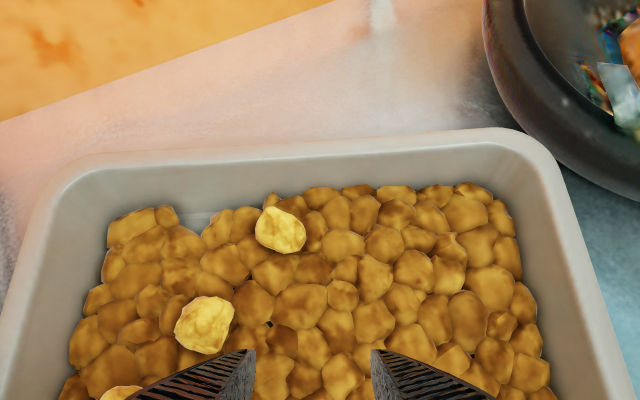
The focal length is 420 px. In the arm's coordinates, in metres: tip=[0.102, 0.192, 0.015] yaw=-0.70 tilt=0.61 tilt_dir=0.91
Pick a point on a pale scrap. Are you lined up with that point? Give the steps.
Pale scrap: at (616, 84)
Spot straight below the gripper: (319, 372)
Gap right in the picture ~ 0.169 m
Gap up in the picture ~ 0.147 m
Picture right, in the arm's axes = (cos(yaw), sin(yaw)) = (cos(-0.70), sin(-0.70)) = (0.765, -0.644)
Picture up, in the arm's axes = (-sin(yaw), cos(yaw)) = (0.644, 0.765)
Move = gap right * picture right + gap up * picture up = 0.169 * (0.765, -0.644) + 0.147 * (0.644, 0.765) = (0.224, 0.004) m
Goal = tip + move = (0.102, 0.192) + (0.224, 0.004) = (0.326, 0.196) m
Distance to move = sqrt(0.224**2 + 0.004**2) = 0.224 m
Lined up (within 0.02 m)? 0.224 >= 0.02, so no
